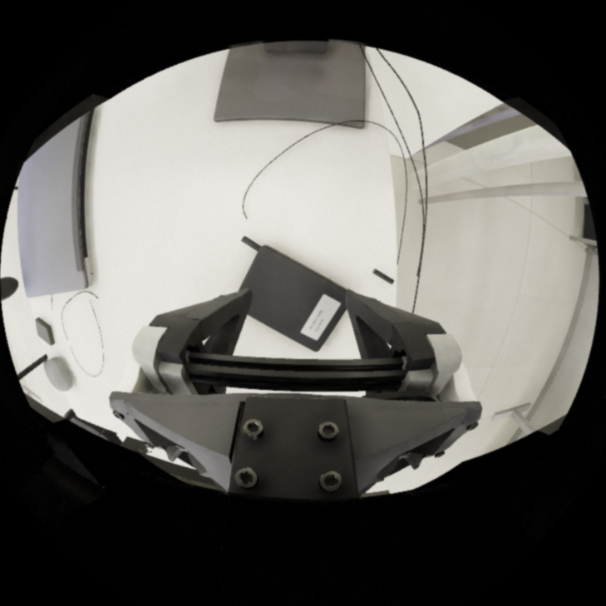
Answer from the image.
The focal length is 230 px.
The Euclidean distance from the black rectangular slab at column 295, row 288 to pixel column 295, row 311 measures 2.2cm.
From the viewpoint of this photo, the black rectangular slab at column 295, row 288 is 20.9cm away.
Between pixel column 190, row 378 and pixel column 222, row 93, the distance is 24.6cm.
